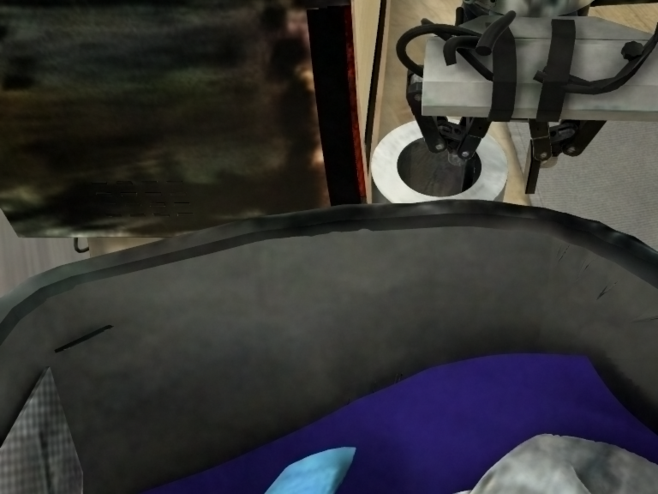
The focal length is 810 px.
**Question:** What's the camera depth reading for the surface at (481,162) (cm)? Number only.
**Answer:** 59.3

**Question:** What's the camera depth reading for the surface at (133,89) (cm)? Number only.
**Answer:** 59.8

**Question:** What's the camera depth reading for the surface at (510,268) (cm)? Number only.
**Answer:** 39.5

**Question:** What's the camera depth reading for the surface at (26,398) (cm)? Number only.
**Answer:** 37.9

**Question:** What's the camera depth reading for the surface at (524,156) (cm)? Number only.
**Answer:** 79.5

